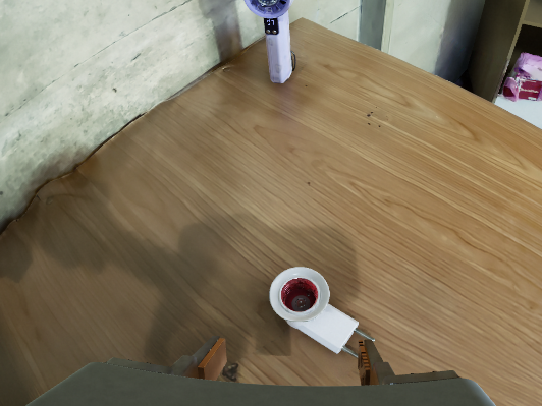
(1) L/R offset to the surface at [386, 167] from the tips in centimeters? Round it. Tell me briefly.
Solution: That's 8cm right.
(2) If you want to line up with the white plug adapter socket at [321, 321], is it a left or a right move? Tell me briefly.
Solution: Looks like right.
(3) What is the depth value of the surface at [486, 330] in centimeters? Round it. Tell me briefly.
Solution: 29cm, roughly.
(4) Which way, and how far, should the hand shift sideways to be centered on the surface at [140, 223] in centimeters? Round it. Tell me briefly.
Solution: It comes to 17cm left.
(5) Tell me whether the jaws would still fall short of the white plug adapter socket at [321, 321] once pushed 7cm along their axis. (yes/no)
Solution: yes
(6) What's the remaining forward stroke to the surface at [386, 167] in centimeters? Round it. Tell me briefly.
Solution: 22cm ahead.
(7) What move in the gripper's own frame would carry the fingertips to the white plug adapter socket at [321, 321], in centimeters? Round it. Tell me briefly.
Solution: You'd move 1cm right, 2cm down and 11cm forward.
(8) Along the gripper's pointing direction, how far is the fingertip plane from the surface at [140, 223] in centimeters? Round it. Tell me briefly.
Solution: That'd be 18cm.
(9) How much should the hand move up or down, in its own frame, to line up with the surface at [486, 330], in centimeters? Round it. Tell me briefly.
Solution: Move the gripper 4cm down.
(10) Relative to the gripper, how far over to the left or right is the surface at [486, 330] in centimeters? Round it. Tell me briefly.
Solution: Approximately 16cm right.
